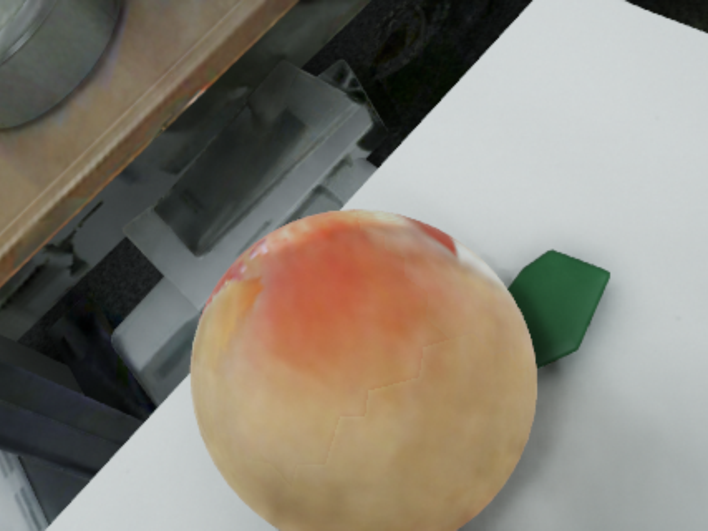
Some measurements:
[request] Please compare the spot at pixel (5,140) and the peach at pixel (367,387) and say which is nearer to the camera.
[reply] the peach at pixel (367,387)
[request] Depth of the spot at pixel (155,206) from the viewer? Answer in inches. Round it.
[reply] about 45 in
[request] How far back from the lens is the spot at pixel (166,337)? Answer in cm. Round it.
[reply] about 107 cm
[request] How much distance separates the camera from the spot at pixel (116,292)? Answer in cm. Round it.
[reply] about 130 cm
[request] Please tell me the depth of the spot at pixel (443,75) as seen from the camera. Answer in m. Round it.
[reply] about 1.20 m
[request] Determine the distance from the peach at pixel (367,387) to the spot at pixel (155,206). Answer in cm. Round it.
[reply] about 104 cm
